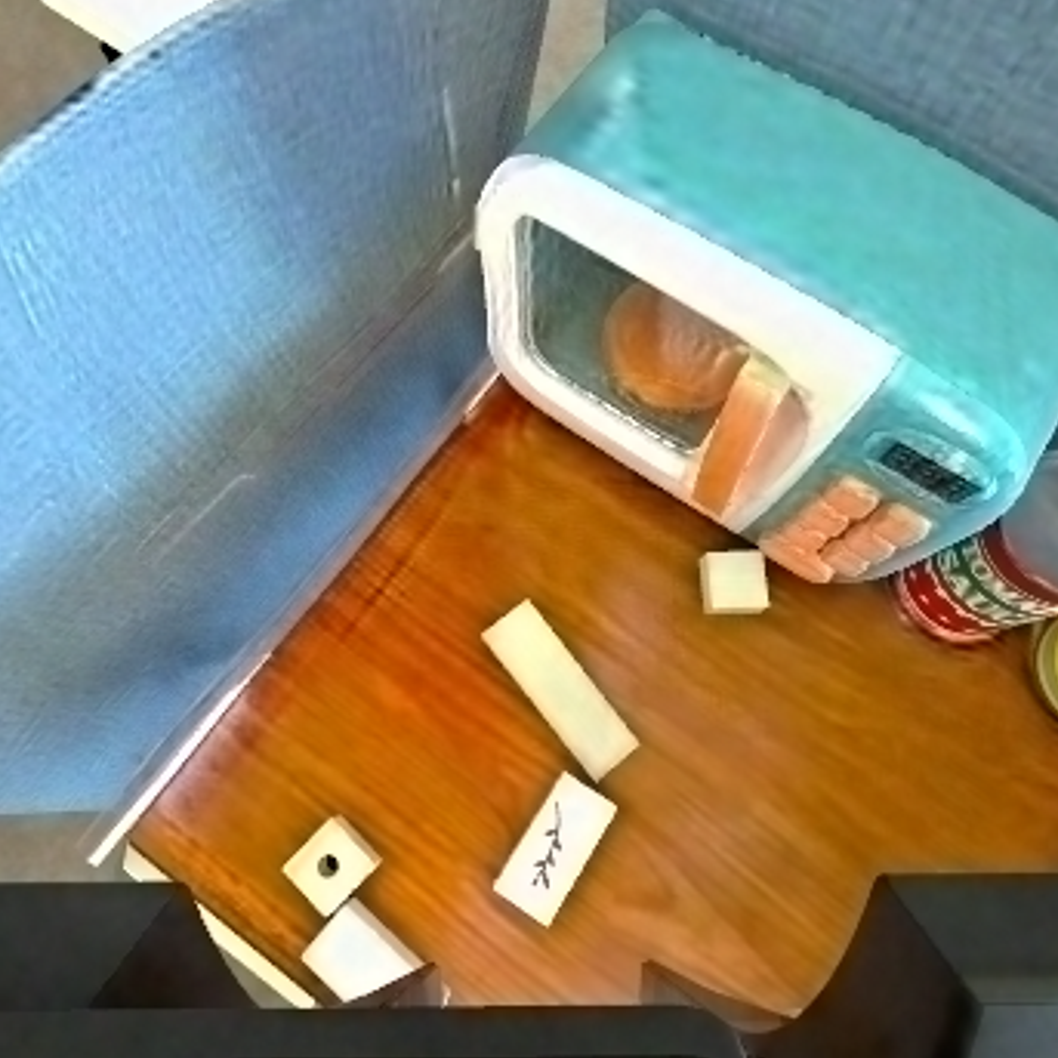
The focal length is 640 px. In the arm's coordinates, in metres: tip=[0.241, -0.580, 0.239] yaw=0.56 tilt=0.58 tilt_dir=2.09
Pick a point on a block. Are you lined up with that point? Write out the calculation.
Block: at (572, 831)
Where the gripper would land: (533, 860)
Error right in the picture: about 0.017 m
Error up in the picture: about 0.013 m
Picture right, in the arm's axes = (cos(yaw), sin(yaw)) = (cos(0.56), sin(0.56)) = (0.847, 0.531)
Picture up, in the arm's axes = (-sin(yaw), cos(yaw)) = (-0.531, 0.847)
Move = error right * picture right + error up * picture up = 0.017 * (0.847, 0.531) + 0.013 * (-0.531, 0.847) = (0.007, 0.020) m
New position = tip + move = (0.241, -0.580) + (0.007, 0.020) = (0.248, -0.560) m
Distance to move = sqrt(0.007^2 + 0.020^2) = 0.021 m
Lined up (within 0.02 m)? 0.021 >= 0.02, so no
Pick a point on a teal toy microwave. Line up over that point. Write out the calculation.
Teal toy microwave: at (818, 248)
Where the gripper would land: (533, 860)
Error right in the picture: about 0.093 m
Error up in the picture: about 0.206 m
Picture right, in the arm's axes = (cos(yaw), sin(yaw)) = (cos(0.56), sin(0.56)) = (0.847, 0.531)
Picture up, in the arm's axes = (-sin(yaw), cos(yaw)) = (-0.531, 0.847)
Move = error right * picture right + error up * picture up = 0.093 * (0.847, 0.531) + 0.206 * (-0.531, 0.847) = (-0.031, 0.224) m
New position = tip + move = (0.241, -0.580) + (-0.031, 0.224) = (0.210, -0.356) m
Distance to move = sqrt((-0.031)^2 + 0.224^2) = 0.226 m
Lined up to begin with (within 0.02 m)? 0.226 >= 0.02, so no
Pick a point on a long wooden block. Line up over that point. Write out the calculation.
Long wooden block: at (575, 698)
Where the gripper would land: (533, 860)
Error right in the picture: about 0.021 m
Error up in the picture: about 0.073 m
Picture right, in the arm's axes = (cos(yaw), sin(yaw)) = (cos(0.56), sin(0.56)) = (0.847, 0.531)
Picture up, in the arm's axes = (-sin(yaw), cos(yaw)) = (-0.531, 0.847)
Move = error right * picture right + error up * picture up = 0.021 * (0.847, 0.531) + 0.073 * (-0.531, 0.847) = (-0.021, 0.073) m
New position = tip + move = (0.241, -0.580) + (-0.021, 0.073) = (0.220, -0.507) m
Distance to move = sqrt((-0.021)^2 + 0.073^2) = 0.076 m
Lined up to begin with (within 0.02 m)? 0.076 >= 0.02, so no
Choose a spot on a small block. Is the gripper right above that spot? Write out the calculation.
Small block: at (334, 840)
Where the gripper would land: (533, 860)
Error right in the picture: about -0.092 m
Error up in the picture: about 0.010 m
Picture right, in the arm's axes = (cos(yaw), sin(yaw)) = (cos(0.56), sin(0.56)) = (0.847, 0.531)
Picture up, in the arm's axes = (-sin(yaw), cos(yaw)) = (-0.531, 0.847)
Move = error right * picture right + error up * picture up = -0.092 * (0.847, 0.531) + 0.010 * (-0.531, 0.847) = (-0.083, -0.040) m
New position = tip + move = (0.241, -0.580) + (-0.083, -0.040) = (0.158, -0.620) m
Distance to move = sqrt((-0.083)^2 + (-0.040)^2) = 0.092 m
Lined up (within 0.02 m)? 0.092 >= 0.02, so no
